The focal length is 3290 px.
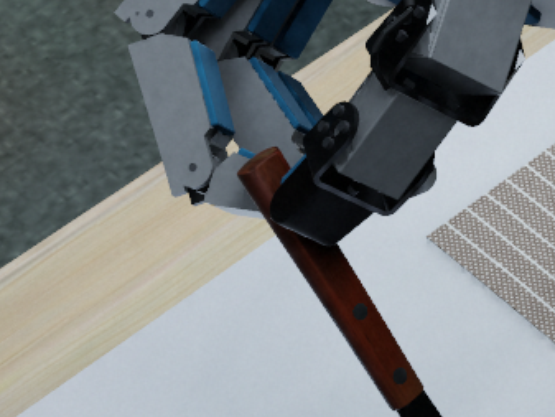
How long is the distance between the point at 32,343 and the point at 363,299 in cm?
40.6

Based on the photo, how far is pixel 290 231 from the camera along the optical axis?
1.106 metres

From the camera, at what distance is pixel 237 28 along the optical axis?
3.819ft

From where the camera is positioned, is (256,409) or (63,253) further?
(63,253)

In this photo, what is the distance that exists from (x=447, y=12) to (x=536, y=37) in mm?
567

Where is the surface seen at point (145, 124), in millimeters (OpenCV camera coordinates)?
(-102, -65, 2542)

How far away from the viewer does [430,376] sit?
1446 mm

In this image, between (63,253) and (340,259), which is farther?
(63,253)

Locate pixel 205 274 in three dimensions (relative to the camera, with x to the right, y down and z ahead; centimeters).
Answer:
(-3.3, 3.0, 152.1)

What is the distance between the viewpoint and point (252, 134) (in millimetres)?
1157

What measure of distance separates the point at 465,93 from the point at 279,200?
0.072 meters

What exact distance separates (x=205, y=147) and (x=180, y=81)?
0.99 inches

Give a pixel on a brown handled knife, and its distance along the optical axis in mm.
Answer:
[368, 346], 1120 mm

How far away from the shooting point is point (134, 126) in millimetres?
2542

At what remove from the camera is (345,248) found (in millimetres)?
1500

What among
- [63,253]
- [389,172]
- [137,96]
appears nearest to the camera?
[389,172]

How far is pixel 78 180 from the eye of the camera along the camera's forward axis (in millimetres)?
2506

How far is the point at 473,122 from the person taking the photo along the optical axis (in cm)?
107.5
